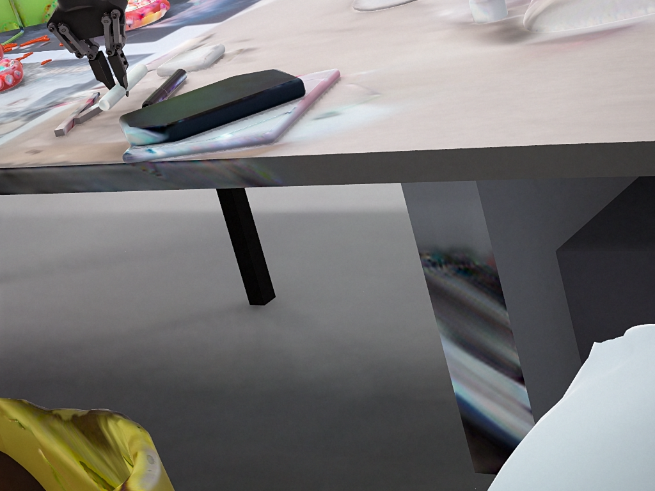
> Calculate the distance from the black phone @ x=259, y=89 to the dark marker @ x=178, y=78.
0.25m
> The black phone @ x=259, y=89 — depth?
2.00m
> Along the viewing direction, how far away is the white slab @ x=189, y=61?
2.29m
